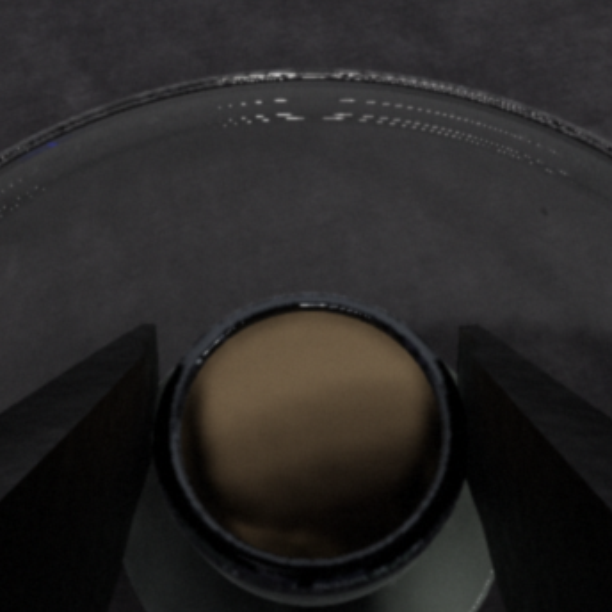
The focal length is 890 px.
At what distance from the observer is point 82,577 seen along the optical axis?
0.348 feet

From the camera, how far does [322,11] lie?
0.983ft

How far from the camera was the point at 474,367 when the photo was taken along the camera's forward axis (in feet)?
0.40

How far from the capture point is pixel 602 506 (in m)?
0.09

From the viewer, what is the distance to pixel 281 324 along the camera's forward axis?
136 mm

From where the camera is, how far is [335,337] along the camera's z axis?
134 mm

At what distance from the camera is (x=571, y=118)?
0.895ft
